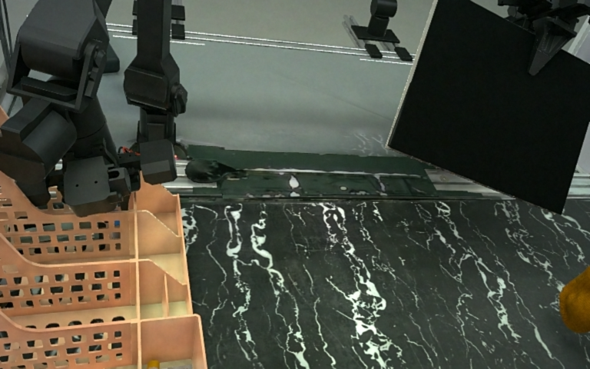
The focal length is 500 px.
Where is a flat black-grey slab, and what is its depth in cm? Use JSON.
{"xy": [475, 104], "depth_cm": 71.1}
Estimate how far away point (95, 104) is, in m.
0.55
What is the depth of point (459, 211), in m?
0.91
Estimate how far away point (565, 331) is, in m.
0.74
